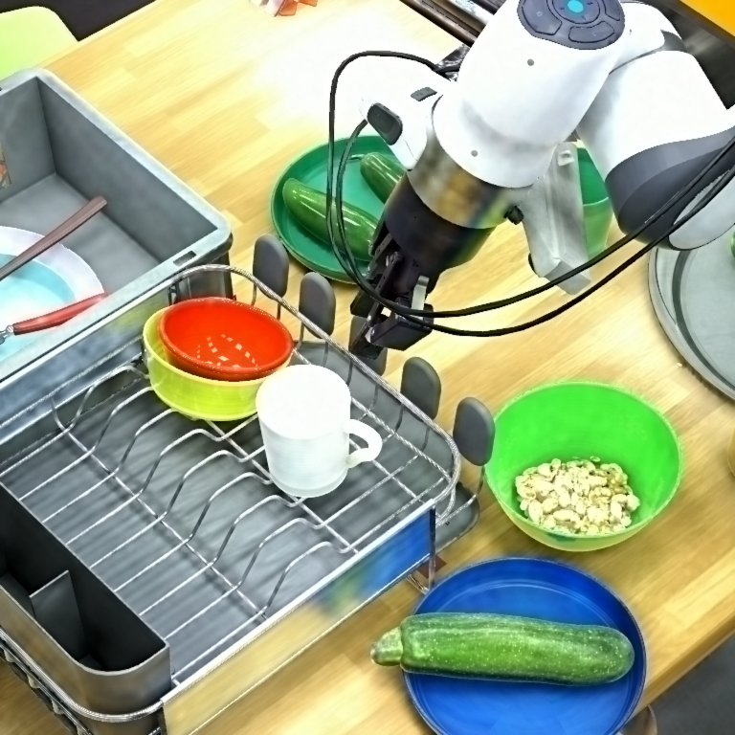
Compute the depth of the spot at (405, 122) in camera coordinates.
1.48 m

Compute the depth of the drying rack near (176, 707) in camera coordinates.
1.51 m

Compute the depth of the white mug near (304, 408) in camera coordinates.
1.71 m

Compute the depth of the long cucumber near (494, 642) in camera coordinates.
1.60 m

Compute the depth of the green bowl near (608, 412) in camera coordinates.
1.75 m

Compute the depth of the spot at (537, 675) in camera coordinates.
1.61 m

